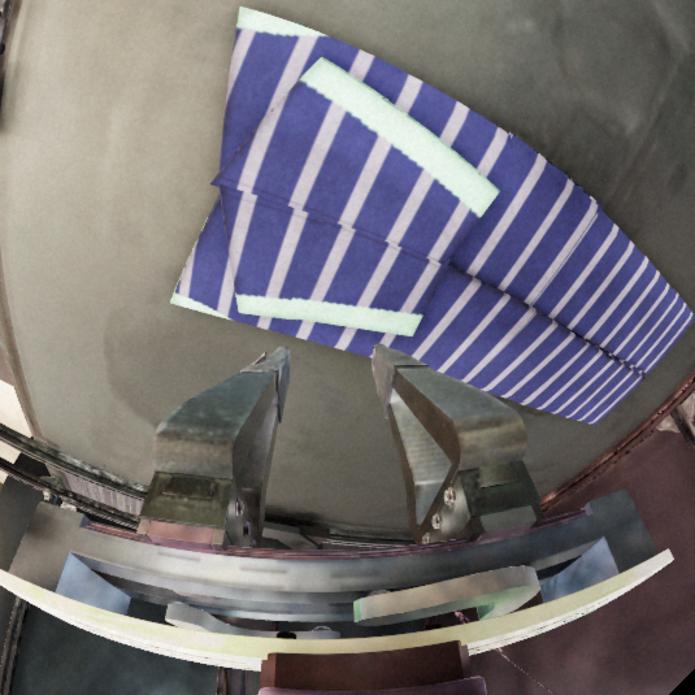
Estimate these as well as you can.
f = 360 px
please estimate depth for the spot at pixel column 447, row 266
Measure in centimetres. Around 19 cm.
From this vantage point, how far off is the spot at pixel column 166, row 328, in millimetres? Around 224 mm.
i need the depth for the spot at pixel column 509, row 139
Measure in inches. Maybe 6 in.
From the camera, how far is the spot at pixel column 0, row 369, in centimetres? 52 cm.
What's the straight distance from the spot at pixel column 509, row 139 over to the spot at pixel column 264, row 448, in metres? It's about 0.18 m.
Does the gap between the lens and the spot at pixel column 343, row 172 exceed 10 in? no
